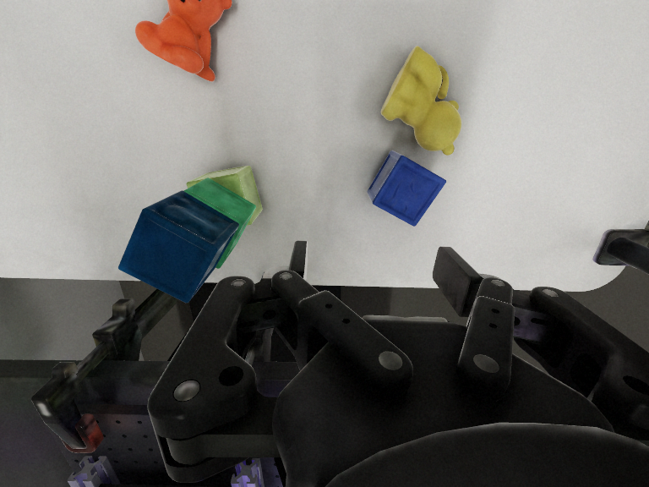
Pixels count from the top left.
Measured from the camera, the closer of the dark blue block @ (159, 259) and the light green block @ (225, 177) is the dark blue block.
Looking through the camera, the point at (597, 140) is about 0.307 meters away.
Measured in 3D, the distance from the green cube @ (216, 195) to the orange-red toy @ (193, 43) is 0.137 meters.
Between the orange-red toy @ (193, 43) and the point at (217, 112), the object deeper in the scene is the point at (217, 112).
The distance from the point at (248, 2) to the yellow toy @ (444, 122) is 0.218 meters.
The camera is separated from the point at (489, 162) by 0.319 meters.
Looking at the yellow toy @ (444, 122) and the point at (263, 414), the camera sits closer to the point at (263, 414).
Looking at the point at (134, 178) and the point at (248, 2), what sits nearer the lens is the point at (248, 2).
